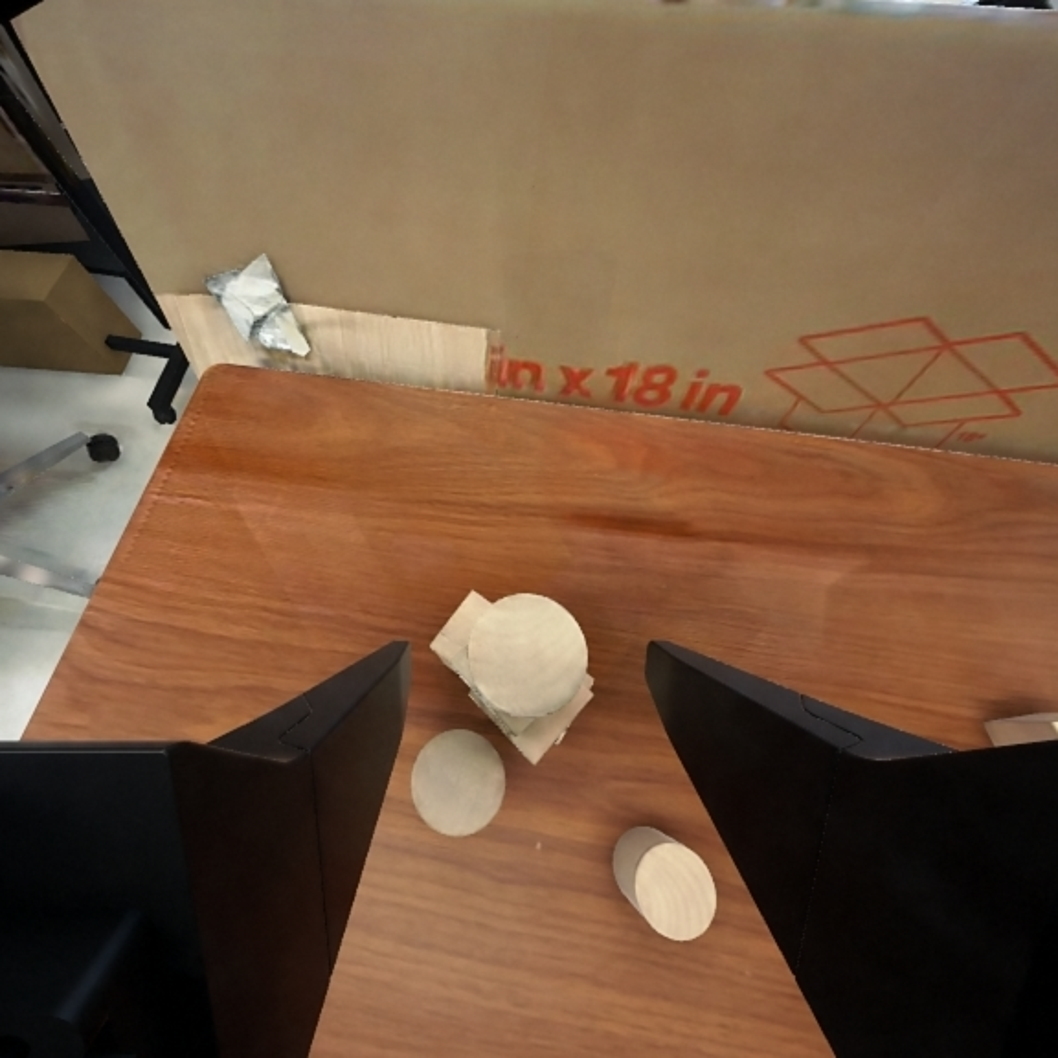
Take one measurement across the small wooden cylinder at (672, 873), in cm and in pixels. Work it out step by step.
Physical size: about 2.9 cm
Edge pixels: (637, 909), (694, 852)
Apparent size = sqrt((694 - 637)^2 + (909 - 852)^2) = 81 px
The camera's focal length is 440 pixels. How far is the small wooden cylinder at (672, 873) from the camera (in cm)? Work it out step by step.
Distance = focal length * physical size / apparent size = 440 * 2.9 / 81 = 15.8 cm
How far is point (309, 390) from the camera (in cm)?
28.3
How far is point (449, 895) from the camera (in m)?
0.183
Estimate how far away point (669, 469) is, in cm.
26.1
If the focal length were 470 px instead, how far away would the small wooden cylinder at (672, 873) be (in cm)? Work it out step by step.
Distance = focal length * physical size / apparent size = 470 * 2.9 / 81 = 16.8 cm
